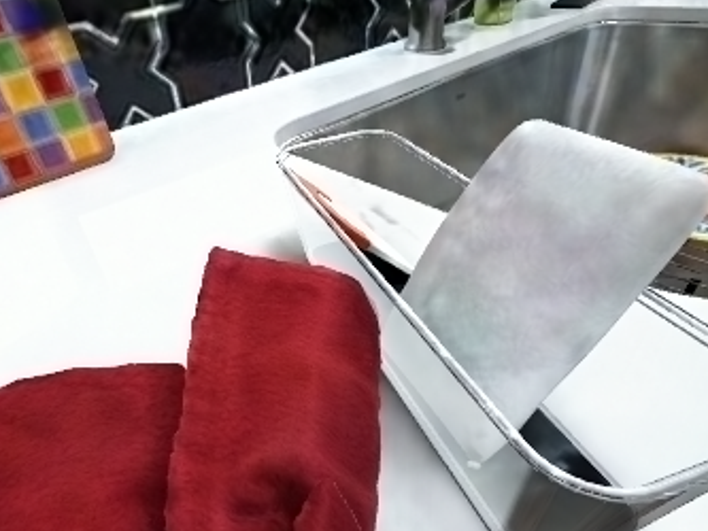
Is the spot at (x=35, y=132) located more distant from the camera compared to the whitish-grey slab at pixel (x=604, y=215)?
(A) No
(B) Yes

B

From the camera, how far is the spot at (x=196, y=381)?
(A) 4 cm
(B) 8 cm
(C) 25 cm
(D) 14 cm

D

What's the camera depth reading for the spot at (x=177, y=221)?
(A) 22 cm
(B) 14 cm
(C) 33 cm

C

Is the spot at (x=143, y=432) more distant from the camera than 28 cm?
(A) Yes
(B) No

B

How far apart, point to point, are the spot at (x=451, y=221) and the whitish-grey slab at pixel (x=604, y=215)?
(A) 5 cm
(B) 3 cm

A

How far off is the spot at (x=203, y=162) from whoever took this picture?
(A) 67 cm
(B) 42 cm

B

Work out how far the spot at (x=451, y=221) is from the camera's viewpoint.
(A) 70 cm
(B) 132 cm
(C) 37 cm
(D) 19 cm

D

